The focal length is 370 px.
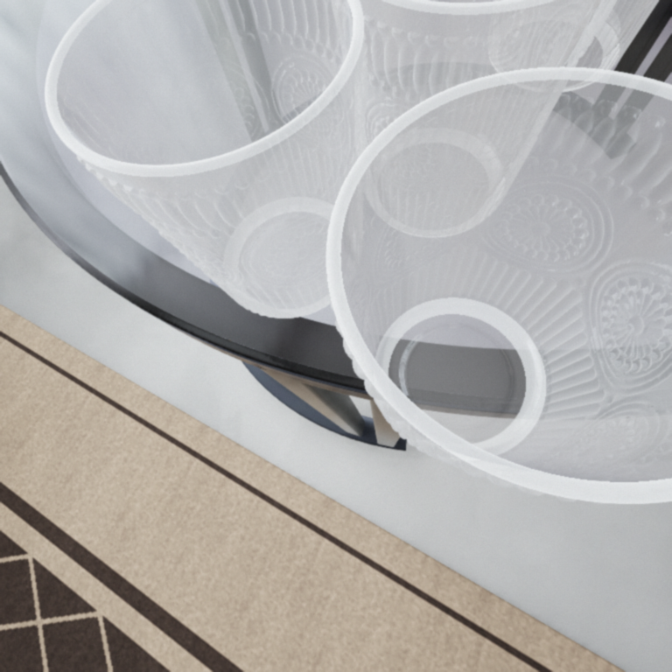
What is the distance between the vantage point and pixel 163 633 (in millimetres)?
510

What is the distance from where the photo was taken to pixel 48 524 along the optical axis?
0.578 meters

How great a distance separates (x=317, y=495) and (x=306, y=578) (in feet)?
0.353

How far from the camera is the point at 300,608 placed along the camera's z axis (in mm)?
500

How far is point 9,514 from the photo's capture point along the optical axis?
591mm

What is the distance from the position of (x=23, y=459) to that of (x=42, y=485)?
6.2cm

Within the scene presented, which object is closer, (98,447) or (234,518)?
(234,518)

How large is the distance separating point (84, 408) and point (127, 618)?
33.1 cm

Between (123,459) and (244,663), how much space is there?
343 mm

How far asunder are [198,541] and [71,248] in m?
0.498

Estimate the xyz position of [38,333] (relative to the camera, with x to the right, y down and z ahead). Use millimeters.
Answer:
(-570, -4, 700)

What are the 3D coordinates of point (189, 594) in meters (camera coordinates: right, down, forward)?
(-0.209, 0.368, 0.522)

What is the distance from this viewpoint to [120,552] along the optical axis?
0.552 metres

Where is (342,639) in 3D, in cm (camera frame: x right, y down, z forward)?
(0.9, 40.0, 48.3)

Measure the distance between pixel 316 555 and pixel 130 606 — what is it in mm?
278

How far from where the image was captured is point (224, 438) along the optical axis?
590mm

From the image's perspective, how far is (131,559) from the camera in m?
0.546

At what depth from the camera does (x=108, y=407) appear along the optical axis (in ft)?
2.076

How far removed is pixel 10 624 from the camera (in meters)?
0.537

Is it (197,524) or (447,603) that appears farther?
(197,524)

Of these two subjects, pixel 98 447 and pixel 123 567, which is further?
pixel 98 447

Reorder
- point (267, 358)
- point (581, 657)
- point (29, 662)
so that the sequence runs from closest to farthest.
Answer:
point (267, 358), point (581, 657), point (29, 662)

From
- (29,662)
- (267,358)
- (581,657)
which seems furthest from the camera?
(29,662)
